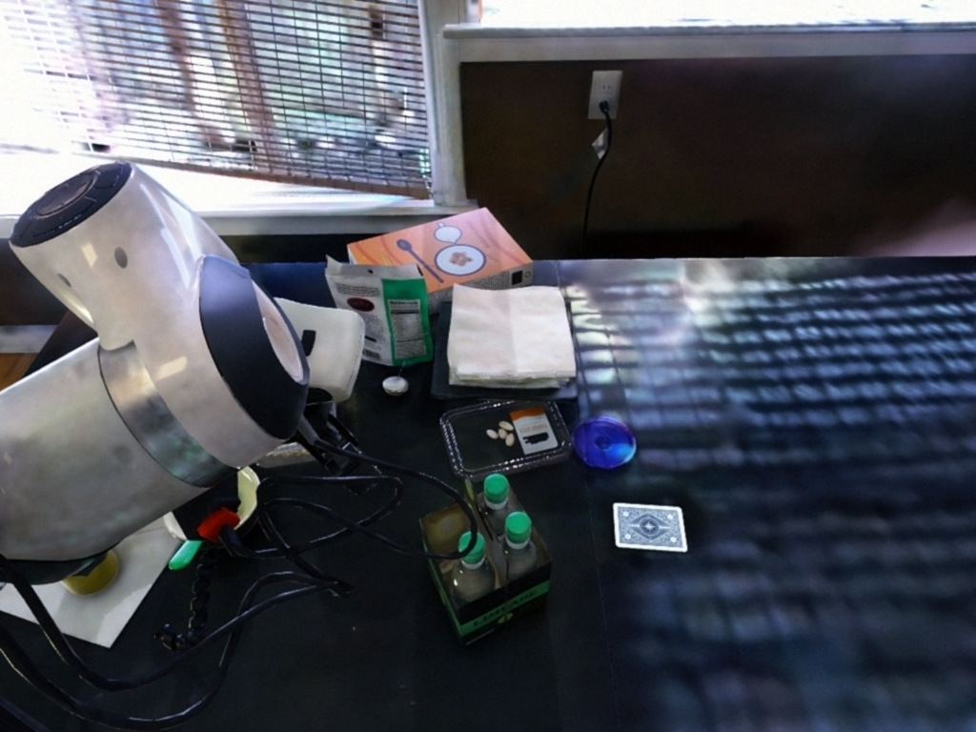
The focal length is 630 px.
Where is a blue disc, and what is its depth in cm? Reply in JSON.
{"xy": [602, 445], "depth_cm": 89.6}
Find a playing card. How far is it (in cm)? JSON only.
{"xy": [630, 531], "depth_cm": 80.6}
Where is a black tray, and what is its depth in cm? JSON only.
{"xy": [502, 394], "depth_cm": 91.9}
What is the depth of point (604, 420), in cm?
92.7
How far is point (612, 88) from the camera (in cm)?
150.0
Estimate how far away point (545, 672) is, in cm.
69.0
